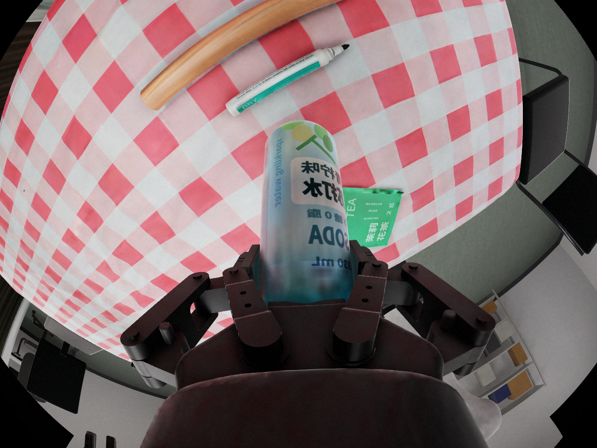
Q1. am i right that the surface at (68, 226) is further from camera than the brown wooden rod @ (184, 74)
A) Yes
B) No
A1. A)

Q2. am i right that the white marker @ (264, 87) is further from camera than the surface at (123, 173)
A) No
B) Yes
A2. A)

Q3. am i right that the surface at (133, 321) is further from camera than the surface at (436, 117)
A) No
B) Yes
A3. B)

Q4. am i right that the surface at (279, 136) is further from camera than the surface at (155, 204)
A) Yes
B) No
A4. B)

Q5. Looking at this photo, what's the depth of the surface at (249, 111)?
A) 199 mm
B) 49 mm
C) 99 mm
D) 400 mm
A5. A)

